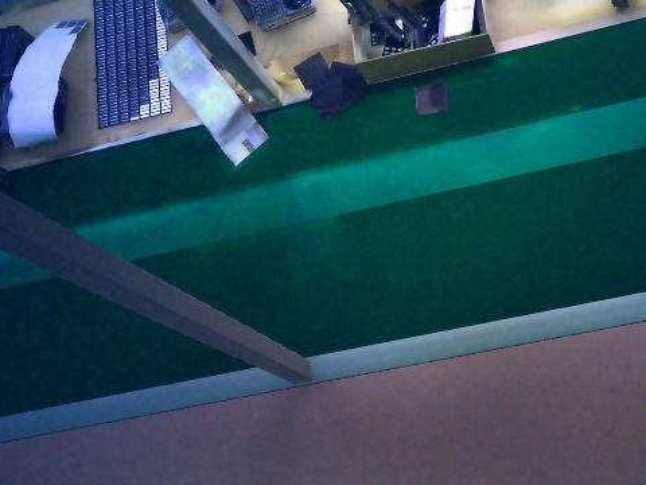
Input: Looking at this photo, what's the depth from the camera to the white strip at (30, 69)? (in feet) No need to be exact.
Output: about 6 ft
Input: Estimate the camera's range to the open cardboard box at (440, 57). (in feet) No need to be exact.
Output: about 6 ft
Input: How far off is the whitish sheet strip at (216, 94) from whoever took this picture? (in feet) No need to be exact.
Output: about 6 ft
